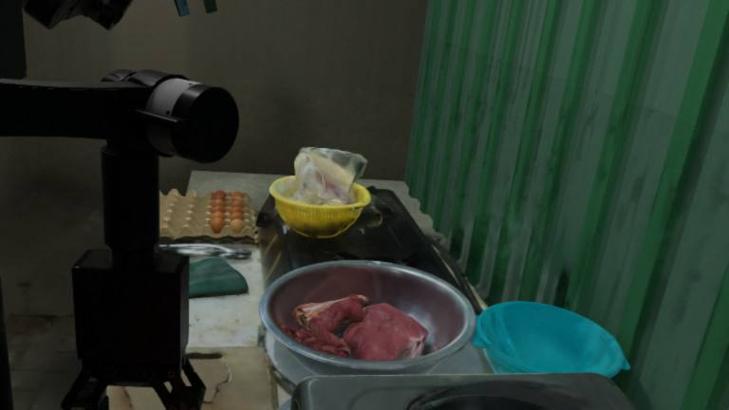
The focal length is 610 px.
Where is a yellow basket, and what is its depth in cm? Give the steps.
Position in the image: (318, 221)
Edge pixels: (275, 203), (360, 213)
Apparent span = sqrt((360 - 275)^2 + (213 - 203)^2) = 86 px
Real span: about 18.2 cm
Distance = focal length * real span / apparent span = 610 * 18.2 / 86 = 129.1 cm
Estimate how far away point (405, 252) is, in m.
1.295
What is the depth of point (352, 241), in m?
1.324
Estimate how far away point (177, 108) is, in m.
0.445
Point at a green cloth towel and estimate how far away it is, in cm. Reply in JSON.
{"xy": [213, 283], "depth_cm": 128.4}
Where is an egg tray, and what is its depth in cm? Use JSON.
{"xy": [177, 220], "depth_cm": 158.4}
